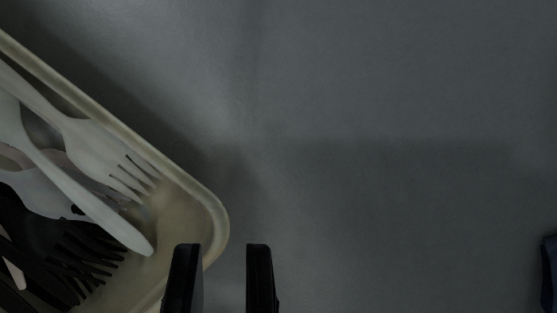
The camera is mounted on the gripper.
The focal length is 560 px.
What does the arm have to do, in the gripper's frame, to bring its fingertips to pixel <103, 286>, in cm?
left 7.4cm, down 10.7cm, forward 11.9cm
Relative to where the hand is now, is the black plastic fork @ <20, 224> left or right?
left
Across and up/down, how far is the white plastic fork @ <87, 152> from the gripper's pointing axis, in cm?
left 7.3cm, down 2.5cm
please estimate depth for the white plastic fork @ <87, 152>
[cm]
27.5cm
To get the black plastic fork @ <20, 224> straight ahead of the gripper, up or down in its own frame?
down
